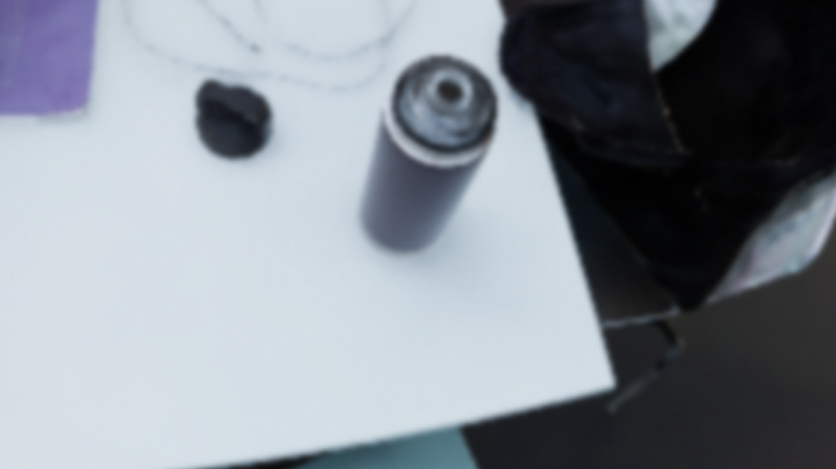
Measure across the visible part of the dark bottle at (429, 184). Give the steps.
True size ≈ 7.9 cm
Edge pixels: (371, 162), (465, 198)
Size in pixels = √((465 - 371)² + (198 - 162)²) = 101 px
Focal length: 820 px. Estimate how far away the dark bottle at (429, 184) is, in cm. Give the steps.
Depth = focal length × true size / size in pixels = 820 × 7.9 / 101 = 64.1 cm
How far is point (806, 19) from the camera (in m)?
0.878
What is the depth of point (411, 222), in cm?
67.2
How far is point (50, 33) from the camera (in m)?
0.799
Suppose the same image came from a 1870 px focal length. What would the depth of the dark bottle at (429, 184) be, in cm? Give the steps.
Depth = focal length × true size / size in pixels = 1870 × 7.9 / 101 = 146.3 cm
